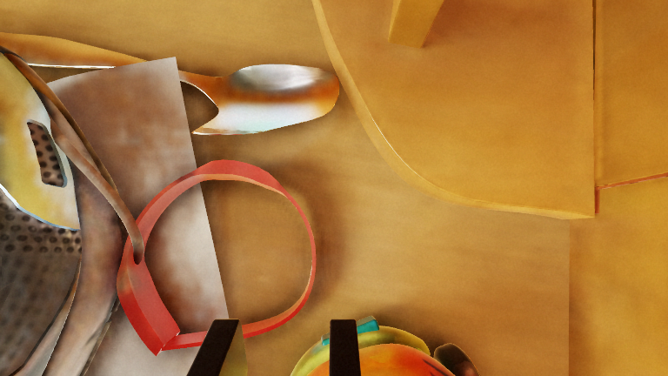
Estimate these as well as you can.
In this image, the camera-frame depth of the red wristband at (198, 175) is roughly 13.9 cm.
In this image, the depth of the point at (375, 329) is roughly 13.6 cm.
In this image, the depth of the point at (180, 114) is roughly 15.7 cm.
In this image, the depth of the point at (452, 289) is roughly 16.0 cm.
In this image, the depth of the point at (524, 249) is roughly 16.5 cm.
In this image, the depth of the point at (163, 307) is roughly 14.6 cm.
